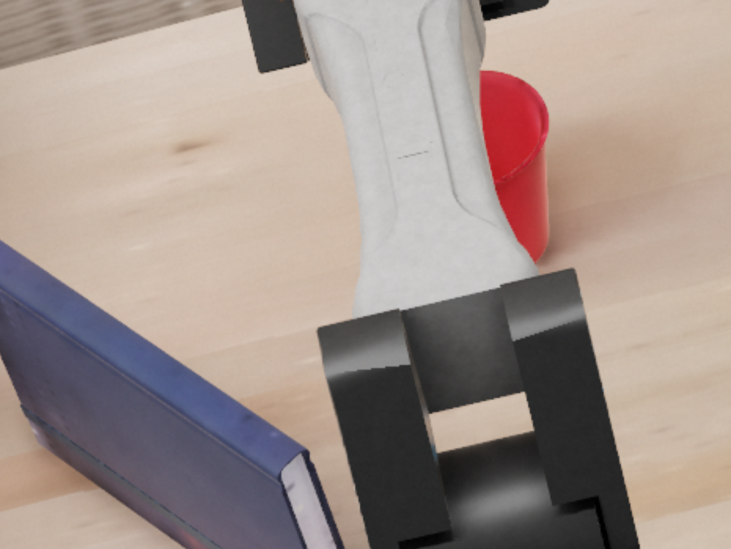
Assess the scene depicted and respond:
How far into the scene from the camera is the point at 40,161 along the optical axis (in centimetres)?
222.1

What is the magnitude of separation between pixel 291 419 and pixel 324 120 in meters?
0.192

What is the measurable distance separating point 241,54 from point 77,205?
12.2 cm

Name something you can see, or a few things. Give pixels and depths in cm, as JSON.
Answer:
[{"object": "blue book", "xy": [112, 438], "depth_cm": 200.4}]

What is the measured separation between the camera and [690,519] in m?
1.991

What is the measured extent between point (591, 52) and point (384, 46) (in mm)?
635

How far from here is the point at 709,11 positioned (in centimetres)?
219.9

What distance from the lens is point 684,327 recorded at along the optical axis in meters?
2.067

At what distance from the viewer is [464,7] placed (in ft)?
5.232

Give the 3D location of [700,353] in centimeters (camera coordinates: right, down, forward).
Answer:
(15.6, 3.7, 205.5)

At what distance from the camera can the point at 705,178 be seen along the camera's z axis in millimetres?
2126

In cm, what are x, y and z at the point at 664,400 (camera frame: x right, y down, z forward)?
(13.8, 5.8, 204.0)

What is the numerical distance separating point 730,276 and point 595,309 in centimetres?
6.6

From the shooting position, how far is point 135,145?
2215 millimetres

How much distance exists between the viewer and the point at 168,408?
1916 millimetres
